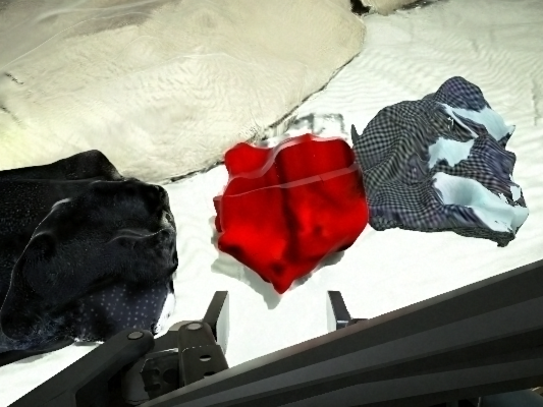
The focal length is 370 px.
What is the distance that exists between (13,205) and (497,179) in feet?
1.866

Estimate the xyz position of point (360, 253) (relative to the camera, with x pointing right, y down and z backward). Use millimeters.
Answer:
(113, 65, -472)

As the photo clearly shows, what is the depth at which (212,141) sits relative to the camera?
0.541 meters

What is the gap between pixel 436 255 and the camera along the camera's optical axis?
0.477 m

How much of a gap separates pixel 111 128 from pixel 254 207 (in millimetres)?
263

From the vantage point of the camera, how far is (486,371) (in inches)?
0.90

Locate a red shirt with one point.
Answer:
[278, 191]

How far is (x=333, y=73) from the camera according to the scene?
2.735 ft

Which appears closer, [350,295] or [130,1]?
[350,295]

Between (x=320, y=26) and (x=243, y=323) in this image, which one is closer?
(x=243, y=323)

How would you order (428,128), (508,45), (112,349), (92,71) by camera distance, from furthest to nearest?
(508,45), (92,71), (428,128), (112,349)

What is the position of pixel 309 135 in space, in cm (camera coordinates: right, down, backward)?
(4.2, -7.6, -41.5)

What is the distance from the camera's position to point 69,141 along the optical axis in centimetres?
52.9

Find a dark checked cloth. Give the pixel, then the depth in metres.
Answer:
(452, 157), 0.513 metres

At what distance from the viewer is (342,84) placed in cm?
78.8

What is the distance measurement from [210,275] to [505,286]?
440mm

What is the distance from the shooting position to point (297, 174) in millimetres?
418

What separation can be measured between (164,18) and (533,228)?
75.8 cm

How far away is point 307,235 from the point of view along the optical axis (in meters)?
0.382
